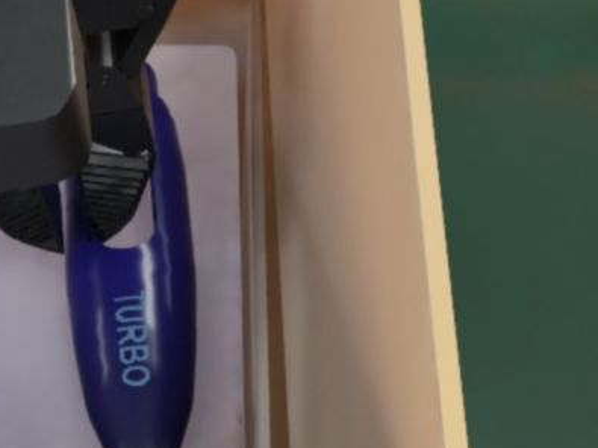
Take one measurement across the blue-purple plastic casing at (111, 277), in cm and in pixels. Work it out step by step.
True size ≈ 3.8 cm
Opposite edges: (65, 282), (194, 269)
Size in pixels = sqrt((194 - 65)^2 + (282 - 269)^2) = 130 px
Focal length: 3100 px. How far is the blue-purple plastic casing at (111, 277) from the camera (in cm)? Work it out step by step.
Depth = focal length * true size / size in pixels = 3100 * 3.8 / 130 = 90.6 cm
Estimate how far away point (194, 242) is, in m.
0.953
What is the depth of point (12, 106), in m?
0.702
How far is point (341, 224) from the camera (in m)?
0.702
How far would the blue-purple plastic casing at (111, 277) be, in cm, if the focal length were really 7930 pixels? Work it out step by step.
Depth = focal length * true size / size in pixels = 7930 * 3.8 / 130 = 231.8 cm
